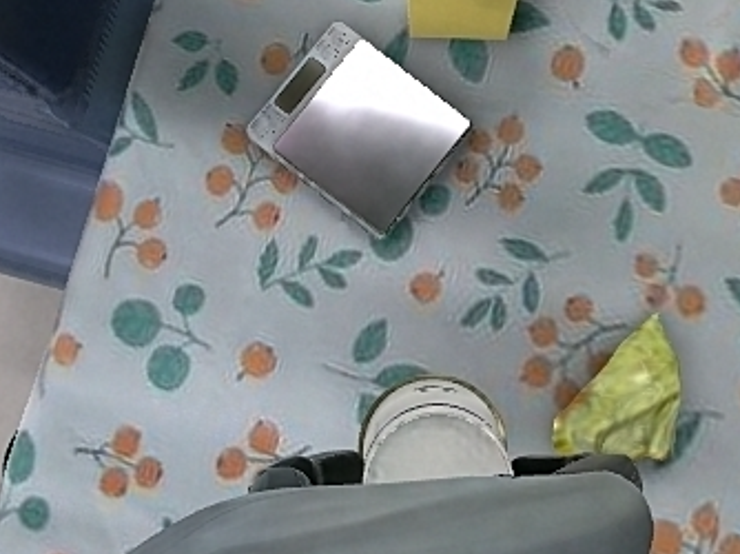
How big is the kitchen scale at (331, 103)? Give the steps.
Physical size ≈ 12.6 cm
Edge pixels: (290, 75), (429, 184)
Apparent size = √((429 − 290)² + (184 − 75)²) = 177 px
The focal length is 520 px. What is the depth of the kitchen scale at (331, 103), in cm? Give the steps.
Depth = focal length × physical size / apparent size = 520 × 12.6 / 177 = 37.0 cm
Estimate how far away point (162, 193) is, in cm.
36.7
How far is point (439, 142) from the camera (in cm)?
35.1
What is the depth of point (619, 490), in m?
0.104
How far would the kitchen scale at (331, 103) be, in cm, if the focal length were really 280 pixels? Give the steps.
Depth = focal length × physical size / apparent size = 280 × 12.6 / 177 = 19.9 cm
